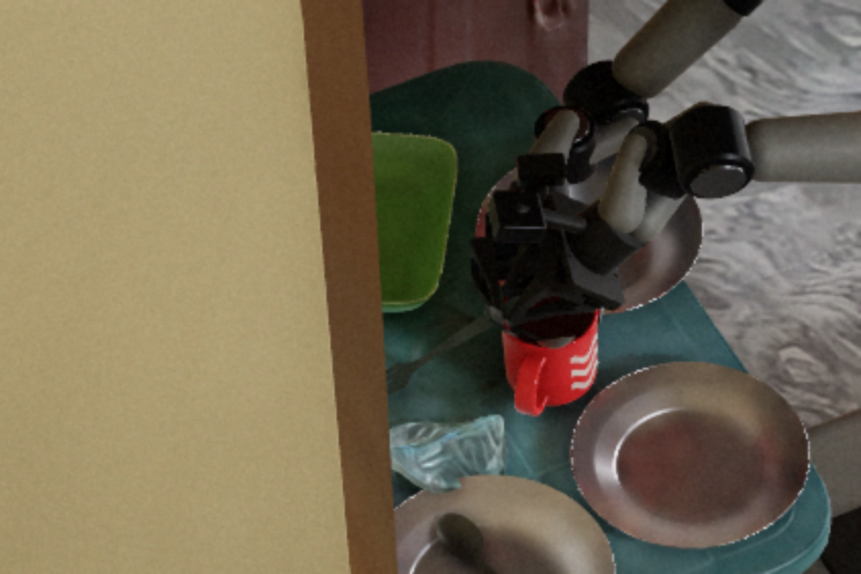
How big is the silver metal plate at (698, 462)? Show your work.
Actual size ≈ 21.0 cm
Opposite edges: (569, 455), (809, 455)
Size in pixels = 809 − 569 = 240 px
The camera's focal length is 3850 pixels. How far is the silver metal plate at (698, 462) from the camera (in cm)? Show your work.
Depth = focal length × actual size / size in pixels = 3850 × 21.0 / 240 = 336.9 cm
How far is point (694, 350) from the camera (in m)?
3.480
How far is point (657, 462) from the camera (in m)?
3.396
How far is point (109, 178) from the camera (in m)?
2.593
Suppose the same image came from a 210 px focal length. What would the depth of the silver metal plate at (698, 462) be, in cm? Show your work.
Depth = focal length × actual size / size in pixels = 210 × 21.0 / 240 = 18.4 cm
